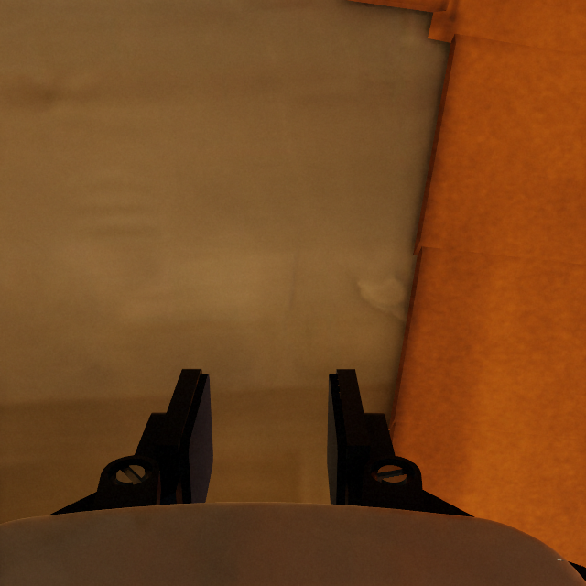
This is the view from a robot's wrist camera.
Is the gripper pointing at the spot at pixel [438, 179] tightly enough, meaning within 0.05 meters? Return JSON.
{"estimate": false}
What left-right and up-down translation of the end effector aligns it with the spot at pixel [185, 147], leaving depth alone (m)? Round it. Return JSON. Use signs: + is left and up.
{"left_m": 0.03, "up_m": 0.07}
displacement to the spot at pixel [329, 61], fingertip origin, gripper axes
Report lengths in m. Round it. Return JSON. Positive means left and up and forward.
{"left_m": -0.02, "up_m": 0.09, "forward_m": 0.07}
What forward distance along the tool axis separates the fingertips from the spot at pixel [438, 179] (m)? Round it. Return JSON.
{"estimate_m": 0.07}
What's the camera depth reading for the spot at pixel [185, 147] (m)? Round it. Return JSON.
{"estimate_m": 0.23}
